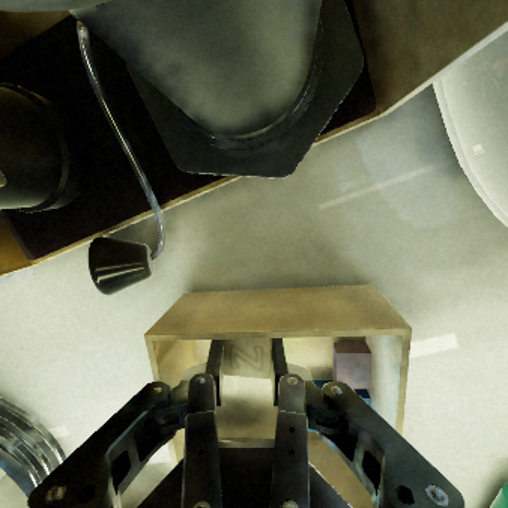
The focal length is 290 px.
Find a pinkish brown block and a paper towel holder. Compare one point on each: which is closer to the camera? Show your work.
Pinkish brown block: at (350, 355), depth ≈ 18.5 cm
Paper towel holder: at (20, 472), depth ≈ 24.9 cm
Compare the depths: 18.5 < 24.9
Closer: pinkish brown block
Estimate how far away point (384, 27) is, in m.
0.116
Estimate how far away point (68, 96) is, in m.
0.162
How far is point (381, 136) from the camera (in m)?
0.162
